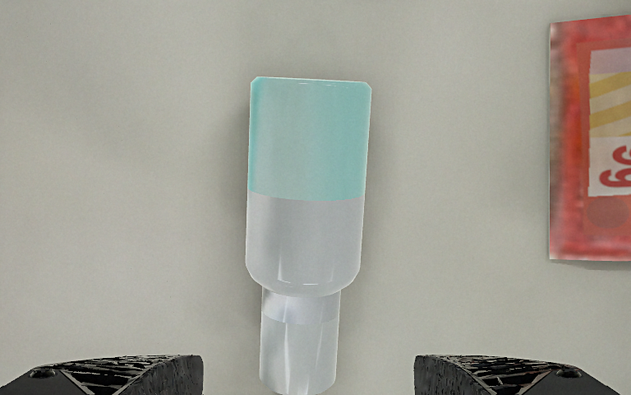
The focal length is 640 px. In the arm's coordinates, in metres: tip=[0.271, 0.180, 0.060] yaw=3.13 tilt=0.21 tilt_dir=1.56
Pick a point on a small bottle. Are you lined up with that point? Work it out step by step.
Small bottle: at (323, 220)
Where the gripper would land: (309, 339)
Offset right in the image ≈ 0.005 m
Offset up in the image ≈ 0.042 m
Image right, in the arm's axes = (cos(yaw), sin(yaw)) = (cos(3.13), sin(3.13)) = (-1.000, 0.012)
Image up, in the arm's axes = (-sin(yaw), cos(yaw)) = (-0.012, -1.000)
Move = offset right · image right + offset up · image up = 0.005 · (-1.000, 0.012) + 0.042 · (-0.012, -1.000) = (-0.006, -0.042) m
Target = tip + move = (0.271, 0.180) + (-0.006, -0.042) = (0.265, 0.138) m
Length of the move = √((-0.006)² + (-0.042)²) = 0.042 m
Lined up (within 0.02 m)? 0.042 ≥ 0.02, so no
